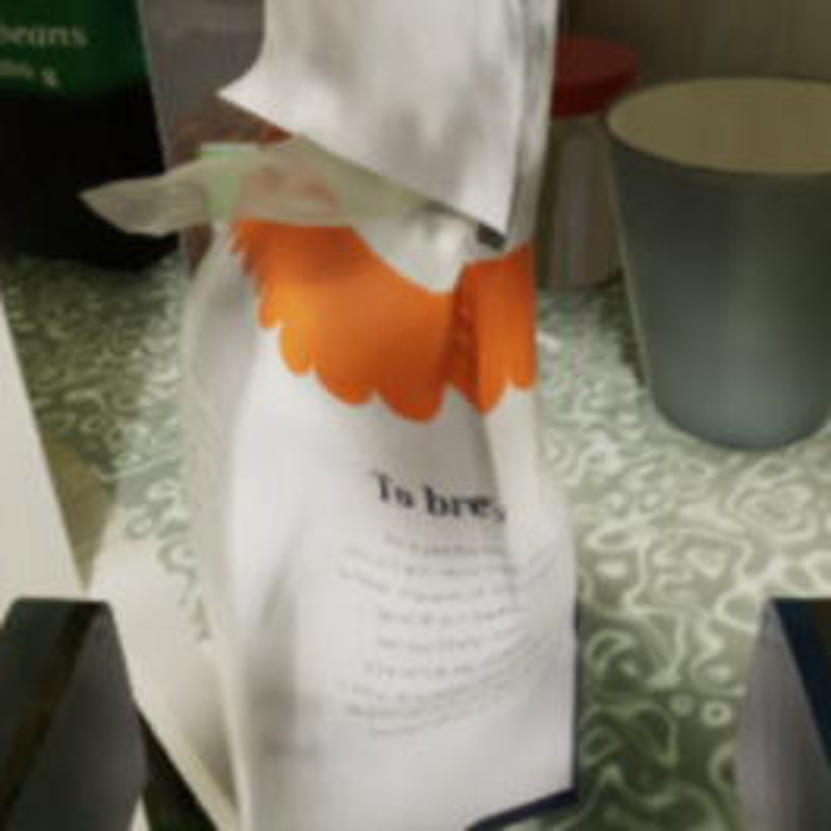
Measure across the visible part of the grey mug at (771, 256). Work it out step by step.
Real size ≈ 12.6 cm
Edge pixels: (771, 73), (771, 450)
Size in the image = 450 - 73 = 377 px
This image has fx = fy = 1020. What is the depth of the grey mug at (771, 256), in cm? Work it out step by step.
Distance from the camera = focal length * real size / size in the image = 1020 * 12.6 / 377 = 34.1 cm
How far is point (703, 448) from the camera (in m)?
0.327
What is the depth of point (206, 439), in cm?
20.2
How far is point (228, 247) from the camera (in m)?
0.213
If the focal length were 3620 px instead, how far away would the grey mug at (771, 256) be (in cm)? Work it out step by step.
Distance from the camera = focal length * real size / size in the image = 3620 * 12.6 / 377 = 121.0 cm
